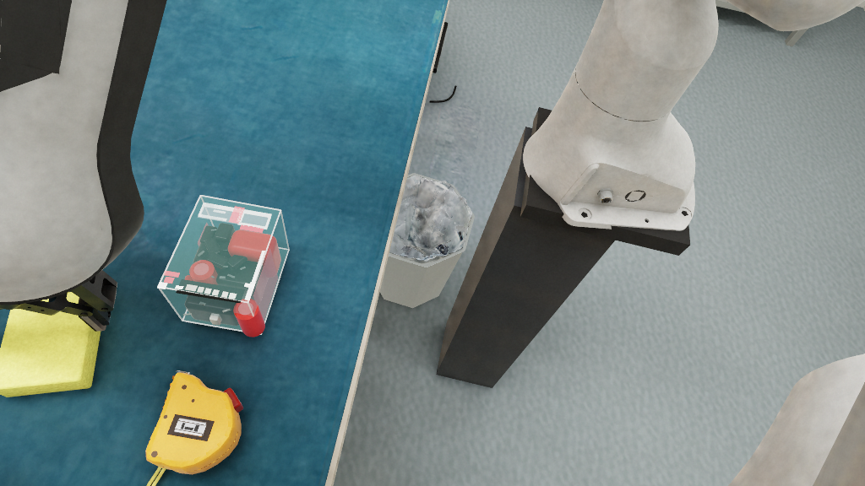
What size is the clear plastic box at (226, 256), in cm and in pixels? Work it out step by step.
True span ≈ 12.7 cm
Opposite edges: (205, 325), (244, 202)
Span in the image = √((244 - 205)² + (325 - 202)²) = 129 px
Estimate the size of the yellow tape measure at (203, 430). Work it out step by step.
True span ≈ 6.9 cm
Opposite edges: (160, 414), (238, 443)
Span in the image = √((238 - 160)² + (443 - 414)²) = 83 px
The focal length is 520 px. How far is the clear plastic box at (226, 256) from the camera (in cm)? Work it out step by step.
Distance = focal length × true span / span in the image = 520 × 12.7 / 129 = 51.2 cm
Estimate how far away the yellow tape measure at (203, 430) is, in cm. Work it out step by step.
Distance = focal length × true span / span in the image = 520 × 6.9 / 83 = 43.2 cm
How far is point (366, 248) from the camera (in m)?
0.59
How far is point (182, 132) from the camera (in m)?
0.64
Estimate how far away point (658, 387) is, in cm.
132.0
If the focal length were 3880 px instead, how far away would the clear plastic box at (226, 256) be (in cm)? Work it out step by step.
Distance = focal length × true span / span in the image = 3880 × 12.7 / 129 = 382.0 cm
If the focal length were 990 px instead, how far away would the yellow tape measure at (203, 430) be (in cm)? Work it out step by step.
Distance = focal length × true span / span in the image = 990 × 6.9 / 83 = 82.3 cm
